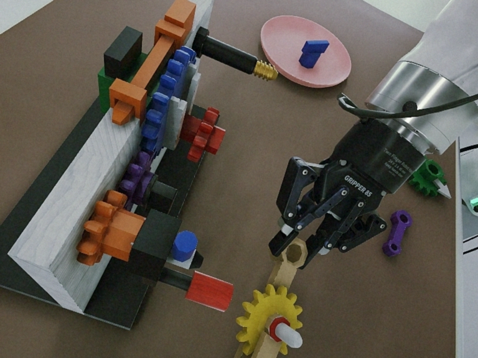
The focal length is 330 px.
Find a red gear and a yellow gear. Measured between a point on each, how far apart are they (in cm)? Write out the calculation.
Red gear: at (205, 138), depth ≈ 31.3 cm
Yellow gear: at (271, 299), depth ≈ 33.2 cm
Offset in the image plane ≈ 17.2 cm
Depth offset = 33.2 − 31.3 = 1.9 cm
Straight-line distance = √(offset in the image plane² + depth offset²) = √(17.2² + 1.9²) = 17.3 cm
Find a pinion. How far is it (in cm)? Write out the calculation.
Pixel: (104, 236)
Edges: (97, 262), (125, 195)
Span in pixels = √((125 − 97)² + (262 − 195)²) = 73 px
Real span ≈ 5.4 cm
Depth = focal length × real span ÷ span in pixels = 330 × 5.4 ÷ 73 = 24.4 cm
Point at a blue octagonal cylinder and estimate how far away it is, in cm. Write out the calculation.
Pixel: (190, 243)
Edges: (174, 242), (194, 250)
Span in pixels = √((194 − 174)² + (250 − 242)²) = 22 px
Real span ≈ 1.5 cm
Depth = focal length × real span ÷ span in pixels = 330 × 1.5 ÷ 22 = 22.5 cm
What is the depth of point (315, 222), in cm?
49.4
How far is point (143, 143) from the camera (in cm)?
27.8
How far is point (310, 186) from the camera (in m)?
0.526
